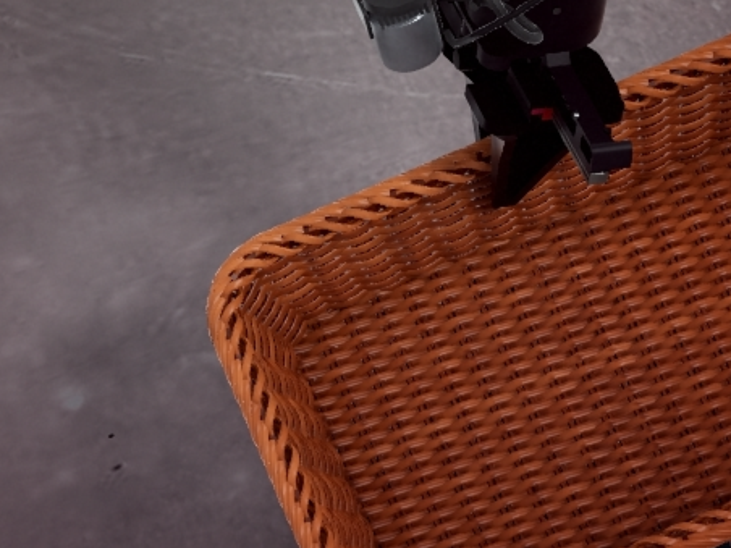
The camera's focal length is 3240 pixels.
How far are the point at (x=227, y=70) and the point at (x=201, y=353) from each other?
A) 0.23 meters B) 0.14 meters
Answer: B) 0.14 meters
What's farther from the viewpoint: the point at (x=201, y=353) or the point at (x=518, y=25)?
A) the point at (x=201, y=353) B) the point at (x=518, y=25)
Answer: A) the point at (x=201, y=353)
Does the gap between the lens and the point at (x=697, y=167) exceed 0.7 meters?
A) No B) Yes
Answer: B) Yes
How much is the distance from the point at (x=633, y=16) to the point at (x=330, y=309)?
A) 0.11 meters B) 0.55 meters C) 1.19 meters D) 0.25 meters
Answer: D) 0.25 meters
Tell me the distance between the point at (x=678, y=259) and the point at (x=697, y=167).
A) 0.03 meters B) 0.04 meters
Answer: B) 0.04 meters
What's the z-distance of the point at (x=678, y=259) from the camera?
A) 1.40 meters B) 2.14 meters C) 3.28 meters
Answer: A) 1.40 meters
